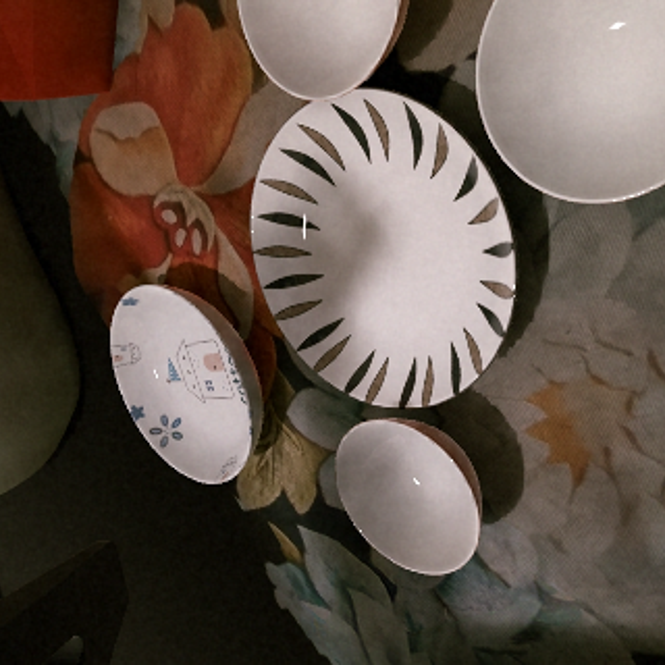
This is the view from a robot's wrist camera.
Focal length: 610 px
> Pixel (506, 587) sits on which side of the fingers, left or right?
Right.
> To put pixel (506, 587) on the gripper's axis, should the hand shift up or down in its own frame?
Down.
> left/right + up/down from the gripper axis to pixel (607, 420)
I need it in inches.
4.6in to the right, then 4.3in down.
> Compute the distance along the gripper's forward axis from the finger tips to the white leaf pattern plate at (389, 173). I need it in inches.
11.9in.
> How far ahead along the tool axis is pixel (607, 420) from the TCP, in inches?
8.7in.
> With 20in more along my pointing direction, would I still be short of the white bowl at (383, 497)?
No.
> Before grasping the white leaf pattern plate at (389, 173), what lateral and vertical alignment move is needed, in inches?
0.4in to the left, then 0.6in up.
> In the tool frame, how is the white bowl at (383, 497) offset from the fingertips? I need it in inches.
0.5in to the left, then 8.2in down, then 10.7in forward.
